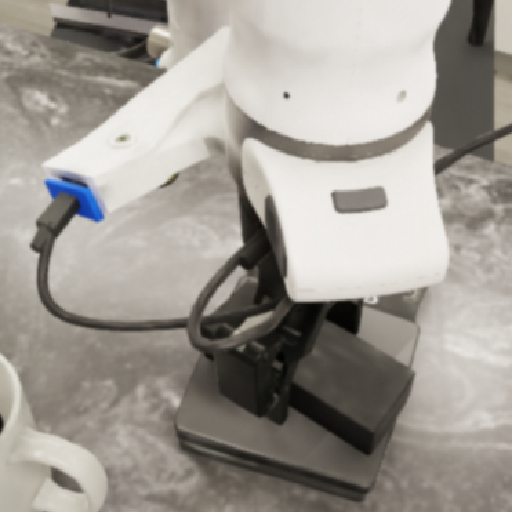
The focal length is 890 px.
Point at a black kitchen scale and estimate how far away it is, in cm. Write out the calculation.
Location: (316, 453)
Endpoints: (182, 398), (380, 468)
Size in the image = √((380 - 182)² + (468 - 398)²) = 210 px
True size ≈ 12.6 cm
Distance from the camera = focal length × true size / size in the image = 890 × 12.6 / 210 = 53.4 cm
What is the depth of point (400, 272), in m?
0.340
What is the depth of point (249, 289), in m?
0.553
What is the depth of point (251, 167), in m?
0.357
